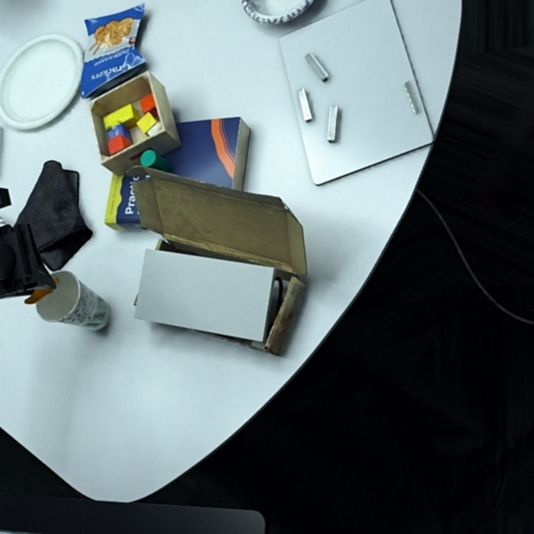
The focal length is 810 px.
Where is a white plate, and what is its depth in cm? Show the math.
Location: (30, 101)
Endpoints: (1, 119), (76, 43)
Size in the image = √((76 − 1)² + (119 − 43)²) = 107 px
True size ≈ 21.5 cm
Depth = focal length × true size ÷ size in the image = 810 × 21.5 ÷ 107 = 162.8 cm
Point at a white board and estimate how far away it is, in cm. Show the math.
Location: (362, 29)
Endpoints: (295, 108), (412, 71)
Size in the image = √((412 − 295)² + (108 − 71)²) = 123 px
True size ≈ 20.0 cm
Depth = focal length × true size ÷ size in the image = 810 × 20.0 ÷ 123 = 131.7 cm
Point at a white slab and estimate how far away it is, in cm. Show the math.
Location: (242, 311)
Endpoints: (199, 330), (211, 258)
Size in the image = √((211 − 199)² + (330 − 258)²) = 73 px
True size ≈ 11.3 cm
Depth = focal length × true size ÷ size in the image = 810 × 11.3 ÷ 73 = 125.4 cm
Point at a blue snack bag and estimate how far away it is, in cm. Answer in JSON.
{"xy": [110, 58], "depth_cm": 154.9}
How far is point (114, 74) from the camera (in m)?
1.53
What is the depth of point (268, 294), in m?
1.22
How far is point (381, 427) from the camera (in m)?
1.93
